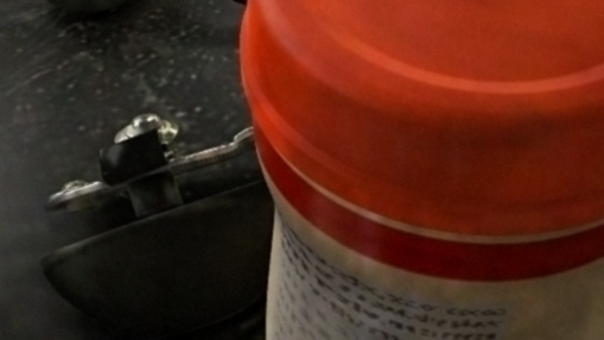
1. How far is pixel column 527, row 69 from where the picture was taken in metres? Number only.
0.149
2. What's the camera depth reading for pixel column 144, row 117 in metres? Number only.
0.345
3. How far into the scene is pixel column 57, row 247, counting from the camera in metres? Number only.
0.350
